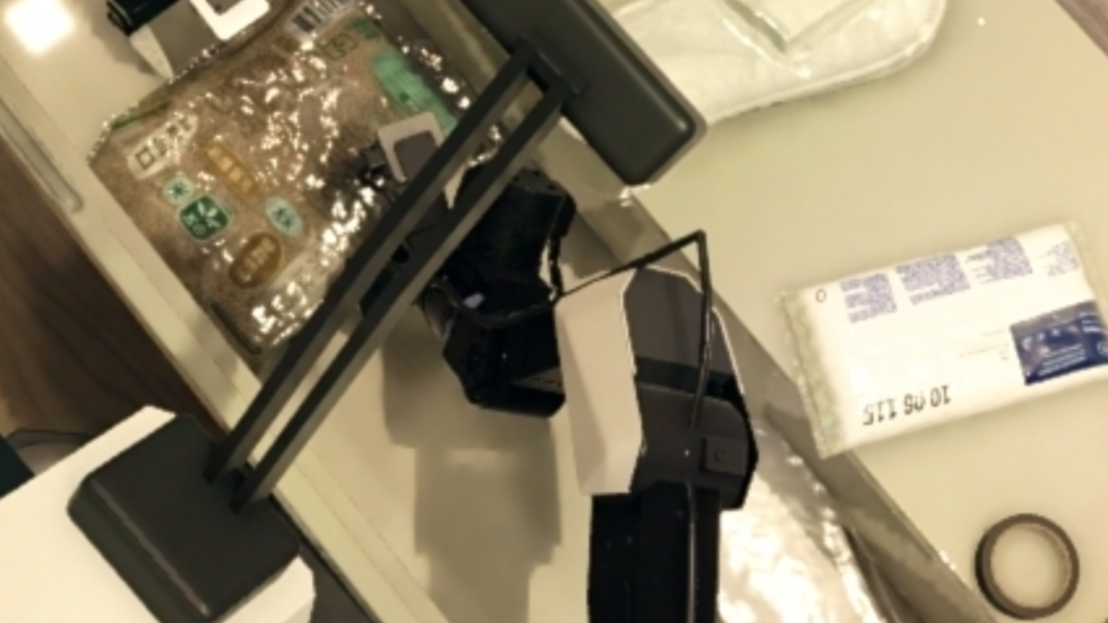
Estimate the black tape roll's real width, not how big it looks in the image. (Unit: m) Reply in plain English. I'd estimate 0.06 meters.
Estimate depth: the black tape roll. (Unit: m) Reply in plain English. Maybe 1.17 meters.
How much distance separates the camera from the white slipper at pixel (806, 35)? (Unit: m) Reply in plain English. That's 1.24 meters.
